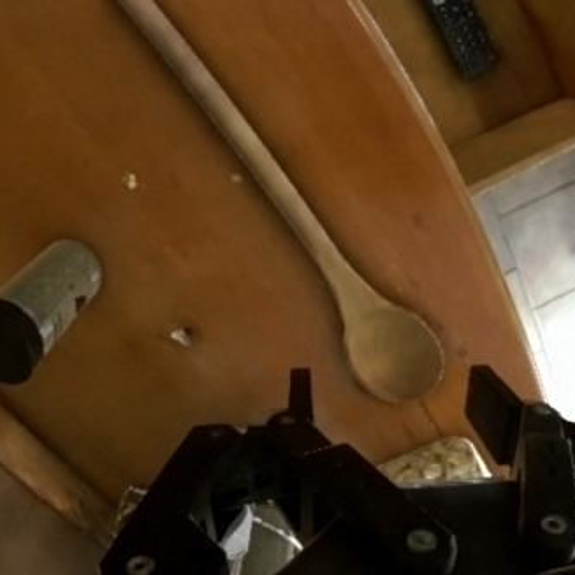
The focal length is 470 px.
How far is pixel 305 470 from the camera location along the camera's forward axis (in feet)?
0.32

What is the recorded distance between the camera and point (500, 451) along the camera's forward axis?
129 mm

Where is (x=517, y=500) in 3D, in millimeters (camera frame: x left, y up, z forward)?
(-50, -44, 84)

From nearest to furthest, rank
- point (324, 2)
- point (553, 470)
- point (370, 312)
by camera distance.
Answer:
point (553, 470), point (324, 2), point (370, 312)

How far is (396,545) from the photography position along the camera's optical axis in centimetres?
6.7

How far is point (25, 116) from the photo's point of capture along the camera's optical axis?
0.23 metres

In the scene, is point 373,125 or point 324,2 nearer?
point 324,2

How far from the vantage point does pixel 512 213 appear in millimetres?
1102

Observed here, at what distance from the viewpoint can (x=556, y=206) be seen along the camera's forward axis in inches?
42.38

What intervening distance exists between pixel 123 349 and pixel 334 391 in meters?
0.15

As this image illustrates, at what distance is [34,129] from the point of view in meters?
0.24

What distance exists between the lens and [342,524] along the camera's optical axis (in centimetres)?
8.1

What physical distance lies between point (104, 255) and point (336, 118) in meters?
0.16

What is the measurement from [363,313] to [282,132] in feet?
0.36

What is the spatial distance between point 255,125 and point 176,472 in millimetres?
185

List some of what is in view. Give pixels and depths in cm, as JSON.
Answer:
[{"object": "wooden spoon", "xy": [396, 357], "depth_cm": 28.2}, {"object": "spice jar", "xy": [43, 291], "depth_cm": 22.0}]

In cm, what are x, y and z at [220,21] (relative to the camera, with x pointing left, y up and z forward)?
(3.4, 13.5, 20.9)

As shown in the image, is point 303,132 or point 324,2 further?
point 303,132
